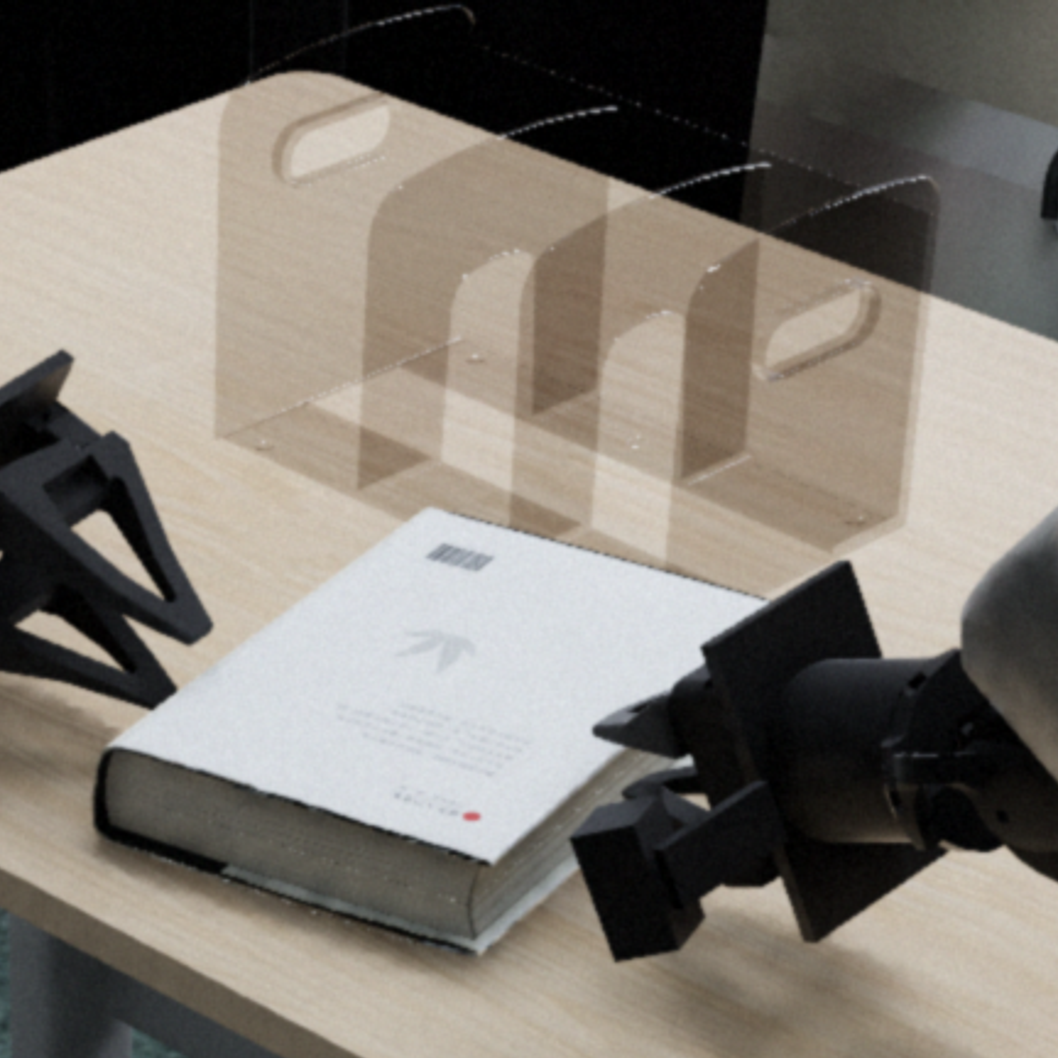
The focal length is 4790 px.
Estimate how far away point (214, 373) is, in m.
1.931
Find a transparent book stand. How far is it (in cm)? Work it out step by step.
Pixel: (738, 358)
Opposite edges: (218, 218), (922, 367)
Size in pixels = √((922 − 218)² + (367 − 218)²) = 720 px
True size ≈ 27.8 cm
Distance = focal length × true size / size in pixels = 4790 × 27.8 / 720 = 184.9 cm
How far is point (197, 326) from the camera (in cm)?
197.1
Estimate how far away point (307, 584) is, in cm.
177.3
